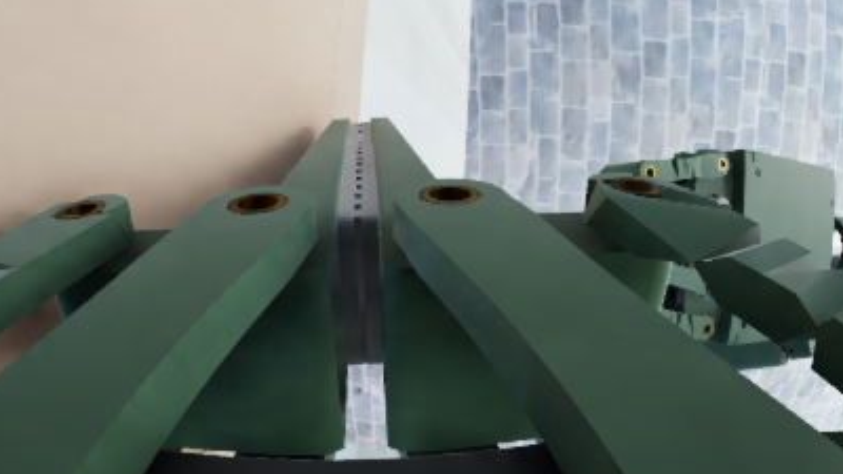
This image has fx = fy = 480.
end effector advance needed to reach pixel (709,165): 5 cm
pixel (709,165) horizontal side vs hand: right
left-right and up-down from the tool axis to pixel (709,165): 15 cm right, then 1 cm down
